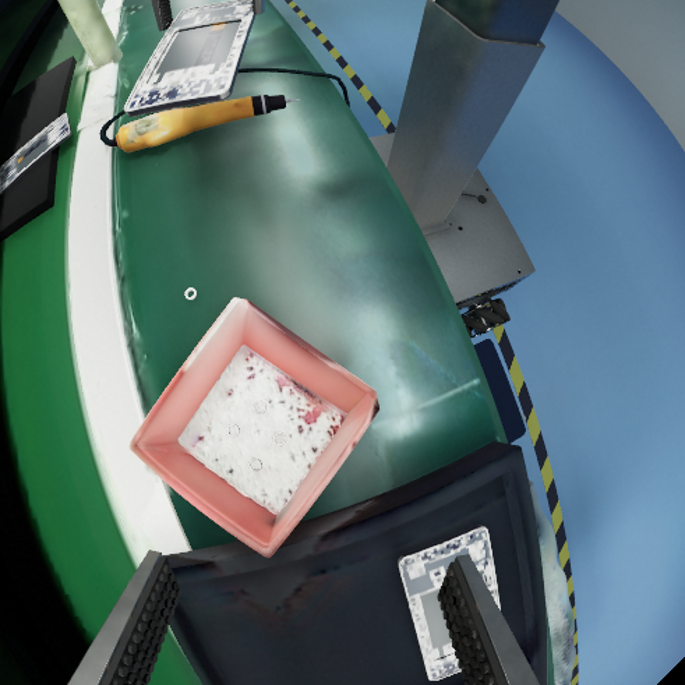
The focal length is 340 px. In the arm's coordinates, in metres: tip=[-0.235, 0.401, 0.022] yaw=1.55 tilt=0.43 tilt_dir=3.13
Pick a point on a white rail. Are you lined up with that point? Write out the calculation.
White rail: at (91, 293)
Spot straight below the gripper: (314, 488)
Error right in the picture ≈ -0.232 m
Error up in the picture ≈ 0.154 m
Picture right, in the arm's axes = (cos(yaw), sin(yaw)) = (cos(1.55), sin(1.55)) = (0.021, 1.000)
Picture up, in the arm's axes = (-sin(yaw), cos(yaw)) = (-1.000, 0.021)
Move = error right × picture right + error up × picture up = -0.232 × (0.021, 1.000) + 0.154 × (-1.000, 0.021) = (-0.159, -0.229) m
Target = tip + move = (-0.235, 0.401) + (-0.159, -0.229) = (-0.394, 0.172) m
Distance to move = √((-0.159)² + (-0.229)²) = 0.279 m
Lined up (within 0.02 m)? 0.279 ≥ 0.02, so no
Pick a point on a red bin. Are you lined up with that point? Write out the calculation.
Red bin: at (183, 479)
Spot straight below the gripper: (314, 488)
Error right in the picture ≈ -0.092 m
Error up in the picture ≈ -0.002 m
Picture right, in the arm's axes = (cos(yaw), sin(yaw)) = (cos(1.55), sin(1.55)) = (0.021, 1.000)
Picture up, in the arm's axes = (-sin(yaw), cos(yaw)) = (-1.000, 0.021)
Move = error right × picture right + error up × picture up = -0.092 × (0.021, 1.000) + (-0.002) × (-1.000, 0.021) = (0.000, -0.092) m
Target = tip + move = (-0.235, 0.401) + (0.000, -0.092) = (-0.235, 0.309) m
Distance to move = √(0.000² + (-0.092)²) = 0.092 m
Lined up (within 0.02 m)? 0.092 ≥ 0.02, so no
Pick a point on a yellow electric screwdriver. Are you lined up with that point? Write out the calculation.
Yellow electric screwdriver: at (191, 120)
Spot straight below the gripper: (314, 488)
Error right in the picture ≈ -0.142 m
Error up in the picture ≈ 0.357 m
Picture right, in the arm's axes = (cos(yaw), sin(yaw)) = (cos(1.55), sin(1.55)) = (0.021, 1.000)
Picture up, in the arm's axes = (-sin(yaw), cos(yaw)) = (-1.000, 0.021)
Move = error right × picture right + error up × picture up = -0.142 × (0.021, 1.000) + 0.357 × (-1.000, 0.021) = (-0.360, -0.135) m
Target = tip + move = (-0.235, 0.401) + (-0.360, -0.135) = (-0.595, 0.266) m
Distance to move = √((-0.360)² + (-0.135)²) = 0.384 m
Lined up (within 0.02 m)? 0.384 ≥ 0.02, so no
